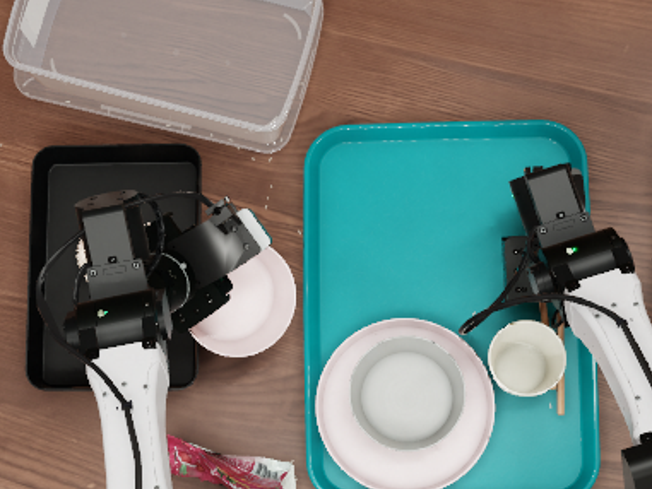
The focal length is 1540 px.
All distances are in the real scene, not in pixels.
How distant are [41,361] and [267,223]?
0.944ft

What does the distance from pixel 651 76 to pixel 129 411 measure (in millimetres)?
768

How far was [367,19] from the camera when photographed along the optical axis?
1.72 meters

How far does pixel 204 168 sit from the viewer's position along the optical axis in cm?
169.3

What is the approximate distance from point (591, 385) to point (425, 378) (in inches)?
6.71

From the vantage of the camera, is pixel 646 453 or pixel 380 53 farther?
pixel 380 53

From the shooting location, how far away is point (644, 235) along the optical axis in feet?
5.45

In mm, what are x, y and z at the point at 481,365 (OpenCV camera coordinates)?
(161, 125, 1608)

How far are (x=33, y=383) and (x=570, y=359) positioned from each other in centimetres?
56.5

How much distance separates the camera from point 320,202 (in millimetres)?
1674

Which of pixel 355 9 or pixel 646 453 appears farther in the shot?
pixel 355 9

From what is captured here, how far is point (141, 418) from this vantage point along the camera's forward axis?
3.983 feet

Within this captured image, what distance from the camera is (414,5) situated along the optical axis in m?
1.72

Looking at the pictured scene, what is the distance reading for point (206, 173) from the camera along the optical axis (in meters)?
1.69

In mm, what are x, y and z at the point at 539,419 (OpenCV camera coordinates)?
(222, 183, 1617)

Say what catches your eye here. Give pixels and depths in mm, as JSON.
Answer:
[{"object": "cream cup", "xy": [517, 358], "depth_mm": 1628}, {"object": "red snack wrapper", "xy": [255, 477], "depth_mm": 1607}, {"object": "light grey bowl", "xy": [409, 385], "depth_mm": 1623}]

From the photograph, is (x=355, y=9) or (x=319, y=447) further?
(x=355, y=9)

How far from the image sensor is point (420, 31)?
171.7 cm
